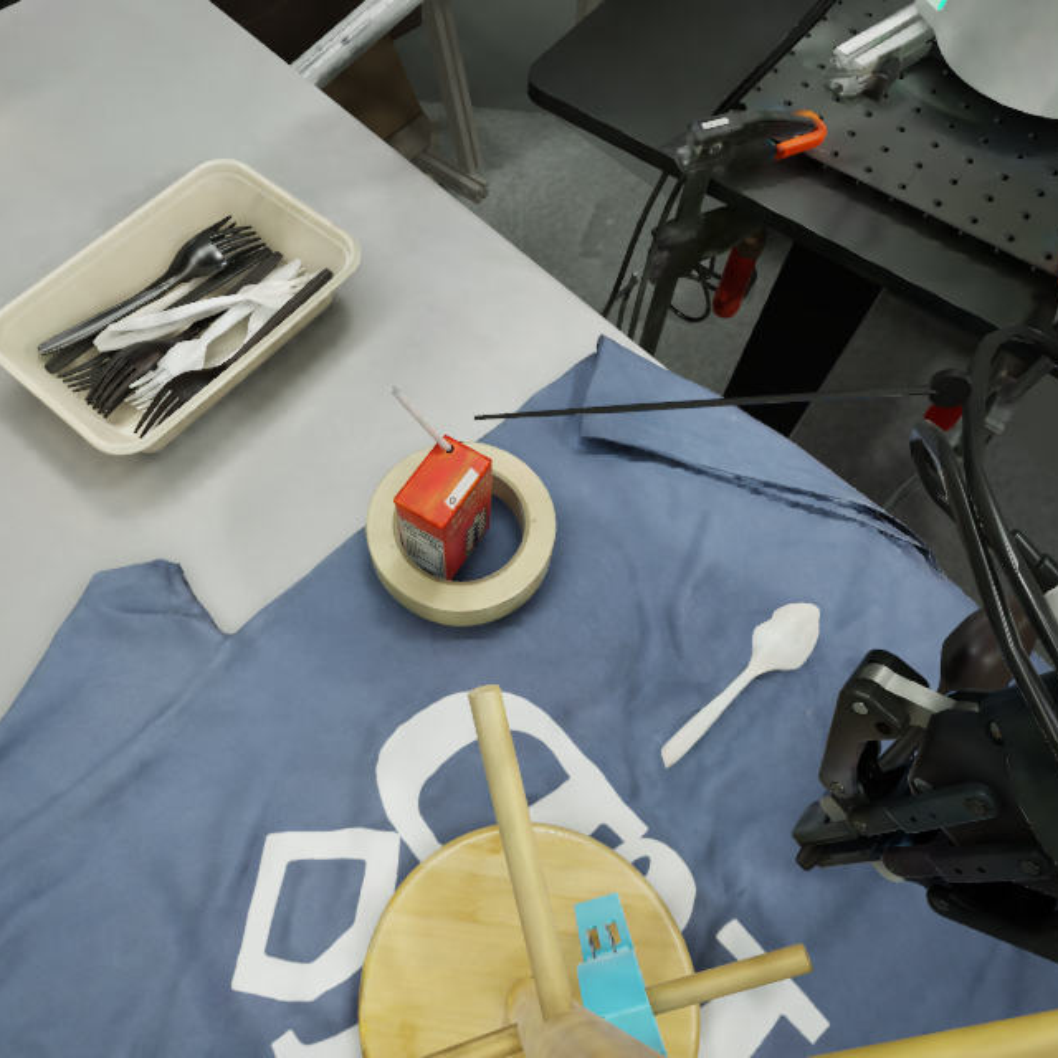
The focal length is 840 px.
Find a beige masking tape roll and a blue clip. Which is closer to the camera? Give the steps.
Beige masking tape roll: pixel (381, 524), depth: about 50.0 cm
Blue clip: pixel (619, 1000), depth: about 28.4 cm
Compare the depths: 28.4 < 50.0
Closer: blue clip
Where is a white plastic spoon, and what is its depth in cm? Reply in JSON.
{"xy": [792, 635], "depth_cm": 48.8}
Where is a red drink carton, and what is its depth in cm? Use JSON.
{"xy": [437, 501], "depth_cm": 43.9}
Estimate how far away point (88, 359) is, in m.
0.587
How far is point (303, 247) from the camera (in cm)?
60.0
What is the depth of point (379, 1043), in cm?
39.5
